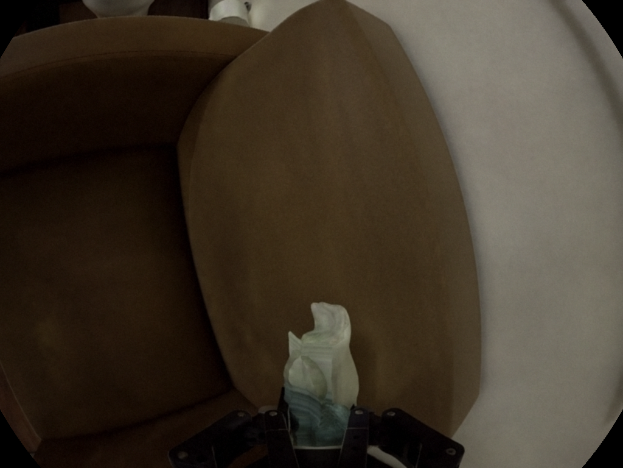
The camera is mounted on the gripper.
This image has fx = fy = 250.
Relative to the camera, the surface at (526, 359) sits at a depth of 19.7 centimeters.
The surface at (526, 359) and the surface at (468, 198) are 22.2 centimeters apart.
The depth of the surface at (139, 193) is 39.3 centimeters.
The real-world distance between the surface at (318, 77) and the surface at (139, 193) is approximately 39.5 centimeters.
